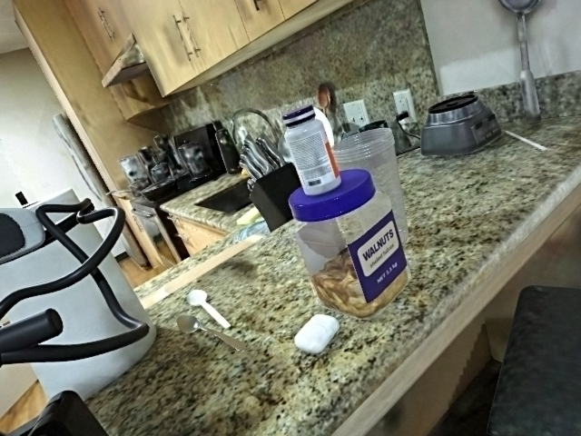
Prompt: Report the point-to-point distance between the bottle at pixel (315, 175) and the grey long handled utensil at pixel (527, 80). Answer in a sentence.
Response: My estimate is 77 centimeters.

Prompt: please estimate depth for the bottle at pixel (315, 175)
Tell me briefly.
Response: 45 centimeters from the camera.

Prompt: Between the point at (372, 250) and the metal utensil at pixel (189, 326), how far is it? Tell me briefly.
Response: ~35 centimeters

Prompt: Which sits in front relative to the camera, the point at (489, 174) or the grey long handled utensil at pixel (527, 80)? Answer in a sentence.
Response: The point at (489, 174) is closest.

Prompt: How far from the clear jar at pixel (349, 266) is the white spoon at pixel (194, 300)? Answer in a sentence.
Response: It comes to 37 centimeters.

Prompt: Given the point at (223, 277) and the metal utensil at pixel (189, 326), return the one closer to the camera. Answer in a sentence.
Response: The metal utensil at pixel (189, 326) is in front.

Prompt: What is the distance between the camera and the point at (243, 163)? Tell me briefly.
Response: Depth: 111 centimeters.

